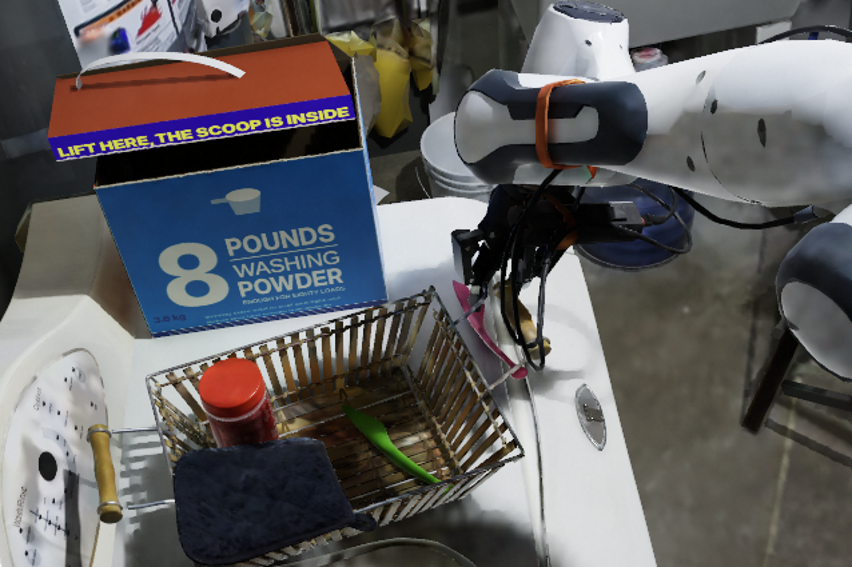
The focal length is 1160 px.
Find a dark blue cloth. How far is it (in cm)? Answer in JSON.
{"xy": [267, 486], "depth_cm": 108.6}
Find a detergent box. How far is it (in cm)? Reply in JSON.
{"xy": [199, 187], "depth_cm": 122.1}
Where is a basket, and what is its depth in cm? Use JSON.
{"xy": [425, 424], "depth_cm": 124.0}
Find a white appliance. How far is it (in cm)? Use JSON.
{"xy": [569, 410], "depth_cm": 129.3}
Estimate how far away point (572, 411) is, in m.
1.294
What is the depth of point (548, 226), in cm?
108.8
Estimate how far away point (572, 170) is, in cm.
100.0
